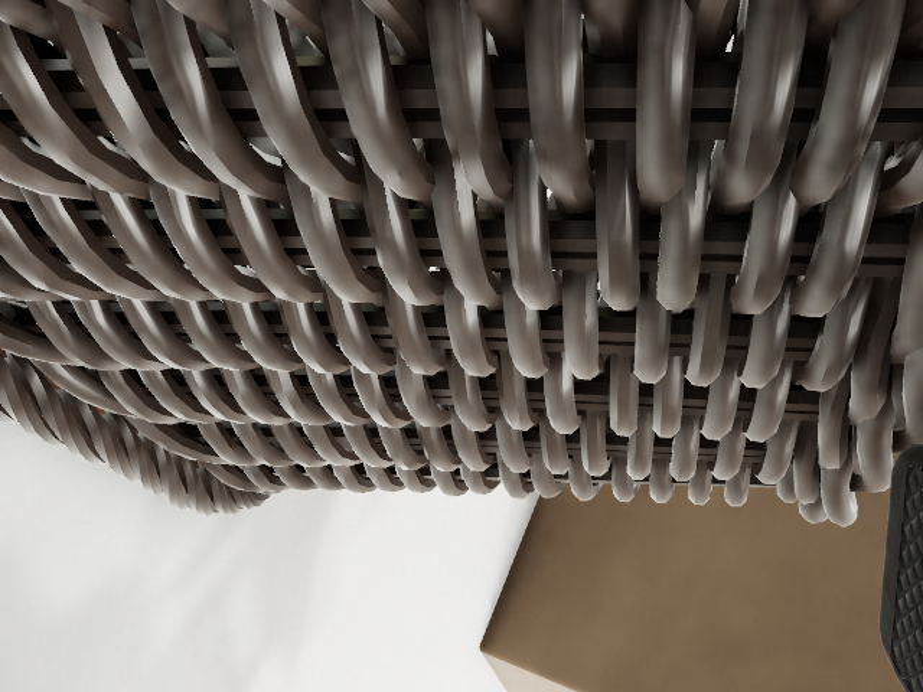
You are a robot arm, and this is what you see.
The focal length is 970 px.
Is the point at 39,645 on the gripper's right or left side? left
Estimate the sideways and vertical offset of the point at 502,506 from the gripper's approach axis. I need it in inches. 1.1 in right, 4.9 in down
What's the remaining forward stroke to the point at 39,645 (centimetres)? 5.5 cm
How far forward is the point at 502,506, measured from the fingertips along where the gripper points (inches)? 13.9 in
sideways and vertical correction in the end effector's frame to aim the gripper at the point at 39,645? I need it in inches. 2.3 in left, 1.5 in down
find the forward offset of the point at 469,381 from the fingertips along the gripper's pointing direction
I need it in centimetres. 2.0 cm
